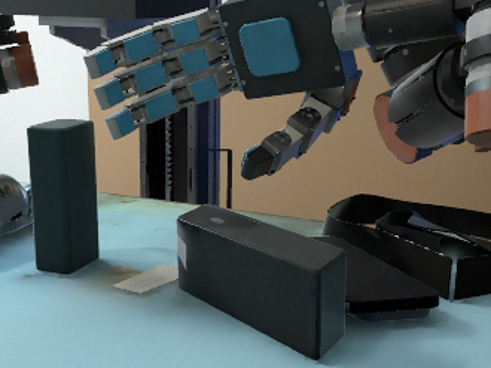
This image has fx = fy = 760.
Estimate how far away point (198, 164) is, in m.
1.438
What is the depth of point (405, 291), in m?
0.537
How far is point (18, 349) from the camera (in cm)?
49.5
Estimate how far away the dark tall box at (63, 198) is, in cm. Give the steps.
Actual span ≈ 12.4 cm
Edge pixels: (60, 119), (66, 273)
Span in the image = √((66 − 60)² + (273 − 119)²) = 154 px
Distance = focal length × actual span ÷ span in the image = 760 × 12.4 ÷ 154 = 61.2 cm
